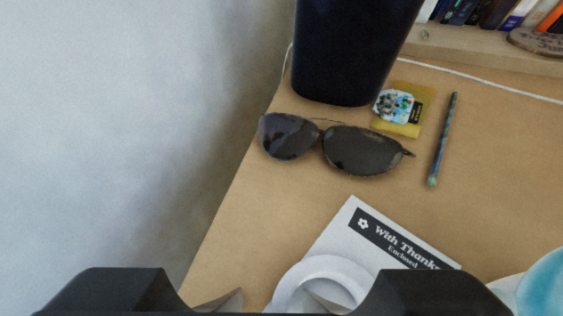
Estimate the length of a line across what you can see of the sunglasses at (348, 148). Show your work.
Actual size: about 14.4 cm
Endpoints: (258, 130), (401, 159)
Size in pixels = sqrt((401 - 258)^2 + (159 - 130)^2) = 146 px
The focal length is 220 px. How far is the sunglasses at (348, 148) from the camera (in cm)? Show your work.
Depth = focal length * actual size / size in pixels = 220 * 14.4 / 146 = 21.7 cm
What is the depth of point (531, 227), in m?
0.187
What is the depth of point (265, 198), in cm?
20.9
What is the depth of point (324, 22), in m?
0.201
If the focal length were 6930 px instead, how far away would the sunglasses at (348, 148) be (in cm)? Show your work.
Depth = focal length * actual size / size in pixels = 6930 * 14.4 / 146 = 683.5 cm
